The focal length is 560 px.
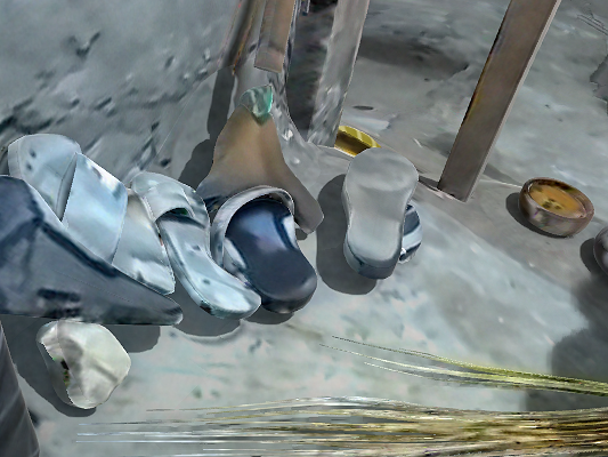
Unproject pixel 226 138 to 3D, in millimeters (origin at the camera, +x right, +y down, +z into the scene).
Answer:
(-86, -100, 628)

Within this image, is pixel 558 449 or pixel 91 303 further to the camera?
pixel 558 449

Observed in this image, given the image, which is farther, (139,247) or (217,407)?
(139,247)

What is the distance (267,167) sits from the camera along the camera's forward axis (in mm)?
657

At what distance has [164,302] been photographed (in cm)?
53.7

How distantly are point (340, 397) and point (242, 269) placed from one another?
16.0 cm

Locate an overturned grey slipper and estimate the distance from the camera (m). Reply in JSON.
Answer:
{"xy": [370, 176], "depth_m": 0.731}

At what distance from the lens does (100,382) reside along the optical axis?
0.476m

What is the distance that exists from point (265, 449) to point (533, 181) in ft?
2.110

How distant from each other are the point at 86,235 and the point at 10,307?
0.079m

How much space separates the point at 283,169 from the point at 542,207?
43.3cm

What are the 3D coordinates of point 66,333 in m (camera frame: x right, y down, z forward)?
(-0.197, 0.087, 0.472)

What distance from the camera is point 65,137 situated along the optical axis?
0.495m

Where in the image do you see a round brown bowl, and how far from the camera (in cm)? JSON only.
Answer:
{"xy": [536, 195], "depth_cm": 89.6}

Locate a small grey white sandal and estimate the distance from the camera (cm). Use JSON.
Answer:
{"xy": [193, 241], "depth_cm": 59.3}

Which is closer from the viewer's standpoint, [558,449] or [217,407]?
[217,407]

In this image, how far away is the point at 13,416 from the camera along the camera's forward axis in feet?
1.305

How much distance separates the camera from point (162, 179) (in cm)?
65.0

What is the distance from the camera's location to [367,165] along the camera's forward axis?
0.749 meters

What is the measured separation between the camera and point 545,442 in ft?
1.788

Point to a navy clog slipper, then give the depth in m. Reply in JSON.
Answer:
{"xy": [269, 239], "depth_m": 0.617}
